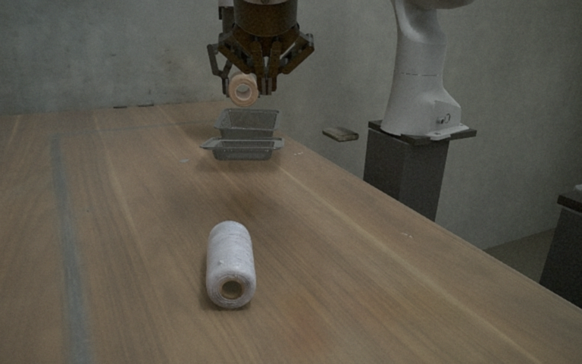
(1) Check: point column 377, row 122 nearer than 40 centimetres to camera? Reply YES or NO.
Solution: NO.
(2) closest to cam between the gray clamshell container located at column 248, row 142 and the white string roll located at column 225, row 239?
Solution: The white string roll.
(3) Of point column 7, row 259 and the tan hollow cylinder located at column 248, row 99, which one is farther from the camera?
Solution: The tan hollow cylinder located at column 248, row 99.
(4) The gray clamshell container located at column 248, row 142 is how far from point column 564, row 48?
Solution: 184.4 centimetres.
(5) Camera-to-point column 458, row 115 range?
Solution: 104.7 centimetres.
